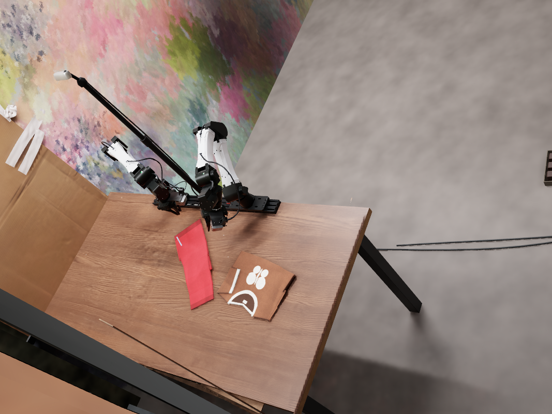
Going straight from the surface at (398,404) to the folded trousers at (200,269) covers 1.03 m.
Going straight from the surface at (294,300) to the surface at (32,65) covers 1.78 m.
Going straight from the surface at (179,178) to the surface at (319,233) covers 1.60 m.
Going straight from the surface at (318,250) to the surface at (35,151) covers 1.55 m.
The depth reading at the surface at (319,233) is 2.40 m.
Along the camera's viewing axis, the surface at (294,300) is 2.28 m out.
